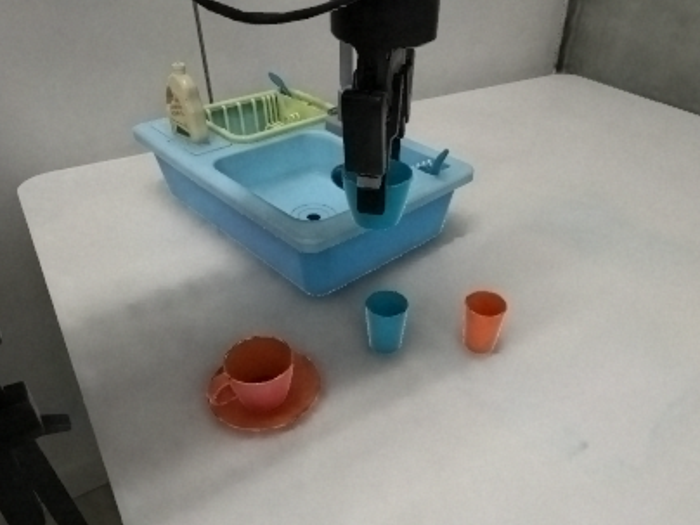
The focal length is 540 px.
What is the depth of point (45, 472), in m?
0.438
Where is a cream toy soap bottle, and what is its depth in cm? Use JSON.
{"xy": [189, 123], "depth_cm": 64.9}
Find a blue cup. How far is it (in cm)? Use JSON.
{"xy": [383, 333], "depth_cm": 50.8}
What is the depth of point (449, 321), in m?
0.573
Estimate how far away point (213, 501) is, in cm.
39.9
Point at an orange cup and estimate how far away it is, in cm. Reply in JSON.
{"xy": [265, 364], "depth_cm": 48.8}
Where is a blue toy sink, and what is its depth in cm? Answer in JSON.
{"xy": [311, 215], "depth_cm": 67.6}
